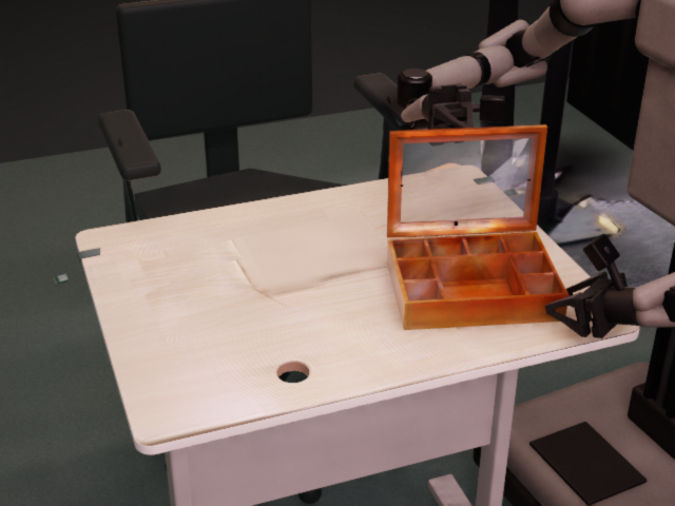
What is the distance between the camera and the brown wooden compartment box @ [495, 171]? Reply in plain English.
The range from the camera to the brown wooden compartment box @ [495, 171] is 173 centimeters.
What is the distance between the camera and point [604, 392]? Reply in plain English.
The range from the camera to point [604, 392] is 235 centimeters.
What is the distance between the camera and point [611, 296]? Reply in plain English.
The range from the camera to point [611, 296] is 155 centimeters.
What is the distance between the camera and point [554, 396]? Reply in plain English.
The range from the camera to point [554, 396] is 233 centimeters.
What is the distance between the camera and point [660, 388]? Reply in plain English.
The range from the camera to point [660, 388] is 215 centimeters.
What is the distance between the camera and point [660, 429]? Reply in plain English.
The range from the camera to point [660, 429] is 218 centimeters.
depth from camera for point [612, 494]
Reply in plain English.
In camera coordinates, point [612, 494] has a depth of 207 centimeters.
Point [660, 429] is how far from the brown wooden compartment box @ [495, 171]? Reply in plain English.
A string stretched from the brown wooden compartment box @ [495, 171] to point [660, 429] would measure 79 centimeters.
